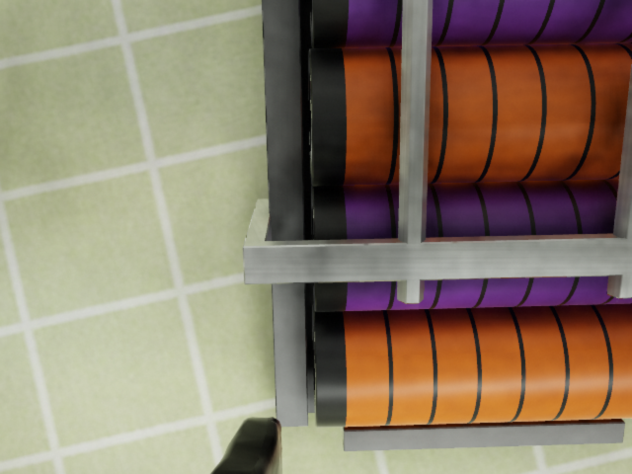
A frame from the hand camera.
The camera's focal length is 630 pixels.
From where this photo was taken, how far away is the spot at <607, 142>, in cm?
approx. 13.0 cm
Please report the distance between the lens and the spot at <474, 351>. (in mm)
approx. 143 mm
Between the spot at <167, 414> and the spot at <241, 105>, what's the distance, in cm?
approx. 9.6 cm
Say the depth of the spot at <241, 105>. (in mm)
approx. 193 mm
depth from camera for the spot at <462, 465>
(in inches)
approx. 7.6 in
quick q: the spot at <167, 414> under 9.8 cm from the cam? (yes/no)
no
